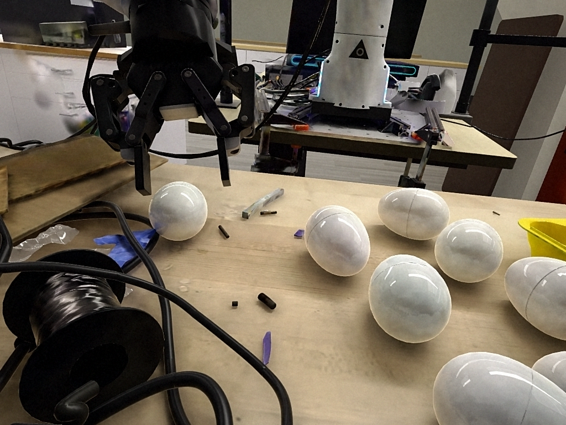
### please estimate depth for the spot at pixel (x=120, y=297)
[a] 0.29 m
[b] 0.21 m
[b] 0.21 m

### please estimate depth for the crumpled tape at pixel (x=51, y=236)
[a] 0.16 m
[b] 0.09 m
[c] 0.27 m
[c] 0.27 m

### please estimate depth for the spot at pixel (x=348, y=32)
[a] 0.36 m
[b] 0.74 m
[b] 0.74 m

### please estimate depth for the white egg at pixel (x=182, y=203)
[a] 0.08 m
[b] 0.15 m
[c] 0.27 m
[c] 0.27 m

